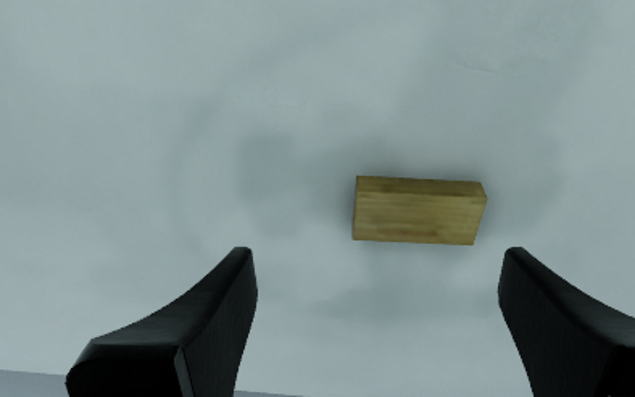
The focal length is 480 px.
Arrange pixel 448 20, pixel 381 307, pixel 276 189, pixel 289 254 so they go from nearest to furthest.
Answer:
1. pixel 448 20
2. pixel 276 189
3. pixel 289 254
4. pixel 381 307

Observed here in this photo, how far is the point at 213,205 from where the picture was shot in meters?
0.240

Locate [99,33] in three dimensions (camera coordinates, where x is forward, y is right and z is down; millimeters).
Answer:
(194, -83, -63)

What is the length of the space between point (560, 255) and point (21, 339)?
32.8 centimetres

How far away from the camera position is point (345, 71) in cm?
19.8

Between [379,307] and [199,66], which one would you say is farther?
[379,307]

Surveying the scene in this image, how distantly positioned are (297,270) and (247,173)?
0.066 m

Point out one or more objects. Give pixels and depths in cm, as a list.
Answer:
- wooden block (437, 212): 21.8 cm

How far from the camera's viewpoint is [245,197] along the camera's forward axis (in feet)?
0.776

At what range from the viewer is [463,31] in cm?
18.7

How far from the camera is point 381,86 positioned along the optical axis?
0.201 metres

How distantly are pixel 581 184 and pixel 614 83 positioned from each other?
2.00 inches

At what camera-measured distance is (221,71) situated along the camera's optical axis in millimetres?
201

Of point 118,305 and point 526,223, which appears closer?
point 526,223

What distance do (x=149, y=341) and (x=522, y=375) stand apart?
29.3 cm

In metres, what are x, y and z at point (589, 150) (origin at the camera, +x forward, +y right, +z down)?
(0.214, 0.126, -0.022)

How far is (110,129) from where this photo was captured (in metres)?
0.218

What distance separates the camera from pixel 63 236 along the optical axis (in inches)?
10.05
